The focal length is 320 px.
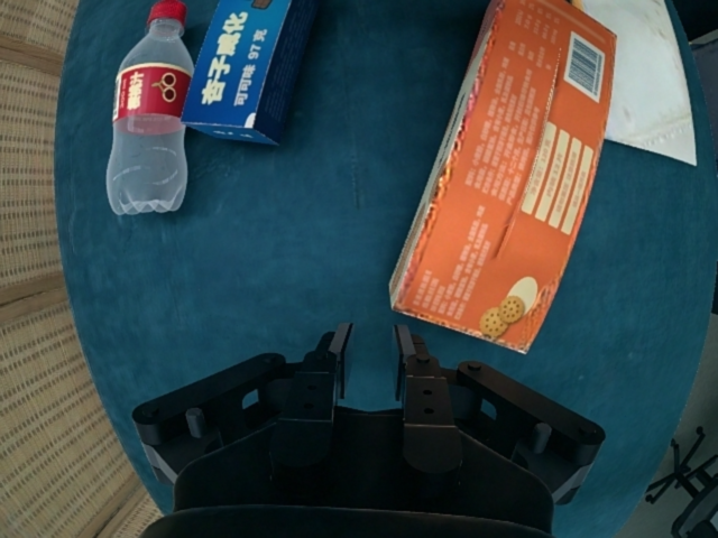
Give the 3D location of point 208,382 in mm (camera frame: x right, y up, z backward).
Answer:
(-48, -36, -88)

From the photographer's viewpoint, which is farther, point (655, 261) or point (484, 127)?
point (655, 261)

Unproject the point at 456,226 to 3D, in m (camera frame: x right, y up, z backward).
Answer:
(0.047, 0.021, -0.149)

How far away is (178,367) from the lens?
0.23 m

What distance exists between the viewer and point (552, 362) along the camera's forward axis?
21.2 cm

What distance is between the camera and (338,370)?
0.12 metres

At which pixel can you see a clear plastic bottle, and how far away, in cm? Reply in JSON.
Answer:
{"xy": [150, 75], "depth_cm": 14.1}

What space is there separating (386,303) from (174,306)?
6.63 inches

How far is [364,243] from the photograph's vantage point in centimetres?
20.6

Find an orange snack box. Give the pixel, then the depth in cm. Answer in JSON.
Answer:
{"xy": [530, 63], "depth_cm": 13.0}

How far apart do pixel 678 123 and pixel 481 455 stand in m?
0.33

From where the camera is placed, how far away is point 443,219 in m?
0.15

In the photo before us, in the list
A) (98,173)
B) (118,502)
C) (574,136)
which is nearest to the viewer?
(574,136)

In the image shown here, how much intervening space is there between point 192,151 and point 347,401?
0.22 metres

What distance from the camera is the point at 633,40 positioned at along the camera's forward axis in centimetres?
15.1

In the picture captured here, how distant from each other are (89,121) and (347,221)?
275mm

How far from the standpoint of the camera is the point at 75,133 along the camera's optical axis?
0.20 m

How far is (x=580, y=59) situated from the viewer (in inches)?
4.96

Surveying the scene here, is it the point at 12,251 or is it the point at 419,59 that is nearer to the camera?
the point at 419,59
